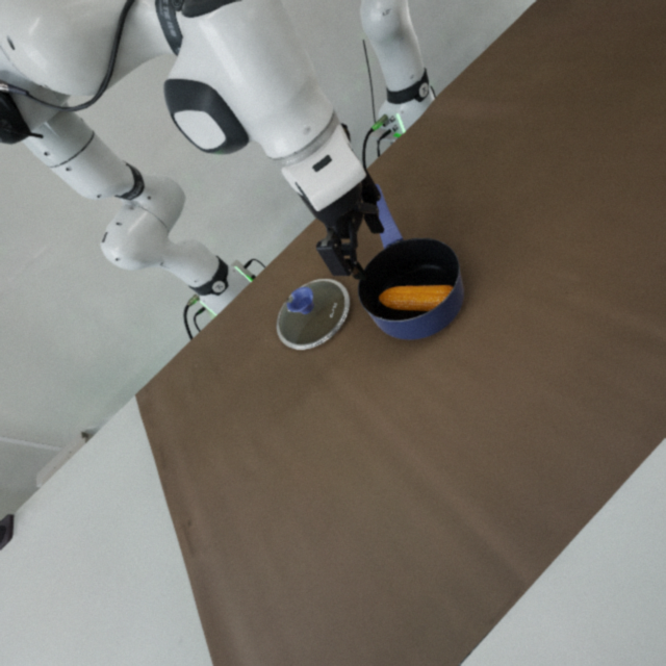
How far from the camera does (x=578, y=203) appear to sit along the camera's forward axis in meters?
0.592

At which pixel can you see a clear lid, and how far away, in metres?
(328, 300), 0.706 metres

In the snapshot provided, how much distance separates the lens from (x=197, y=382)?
0.799 m

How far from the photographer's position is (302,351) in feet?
2.307

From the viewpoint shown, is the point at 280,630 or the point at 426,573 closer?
the point at 426,573

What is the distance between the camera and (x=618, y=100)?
66.3cm

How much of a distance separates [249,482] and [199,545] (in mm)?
130

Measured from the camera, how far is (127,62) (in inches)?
17.57

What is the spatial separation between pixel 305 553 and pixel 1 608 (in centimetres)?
73.0

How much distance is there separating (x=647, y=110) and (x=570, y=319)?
1.494ft

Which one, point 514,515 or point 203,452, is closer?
point 514,515

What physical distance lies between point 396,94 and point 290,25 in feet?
2.809

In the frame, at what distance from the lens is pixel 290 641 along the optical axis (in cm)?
45.8

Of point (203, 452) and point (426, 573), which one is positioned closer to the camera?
point (426, 573)

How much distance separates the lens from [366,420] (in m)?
0.566

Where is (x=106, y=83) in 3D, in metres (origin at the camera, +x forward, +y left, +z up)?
(0.443, 0.290, 0.319)

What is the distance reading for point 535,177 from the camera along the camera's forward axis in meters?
0.660

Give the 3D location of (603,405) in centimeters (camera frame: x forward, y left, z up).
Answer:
(43.4, -33.8, -9.1)
